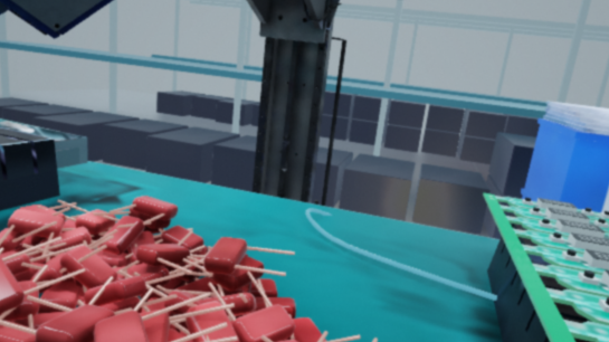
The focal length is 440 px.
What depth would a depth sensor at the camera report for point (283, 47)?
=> Approx. 99.3 cm
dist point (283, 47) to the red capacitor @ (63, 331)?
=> Approx. 95.1 cm
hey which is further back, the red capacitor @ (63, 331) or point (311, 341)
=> Point (311, 341)
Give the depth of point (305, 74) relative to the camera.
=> Approx. 99.2 cm
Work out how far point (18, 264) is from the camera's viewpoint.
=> Approx. 13.5 cm
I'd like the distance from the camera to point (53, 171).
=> Approx. 23.4 cm
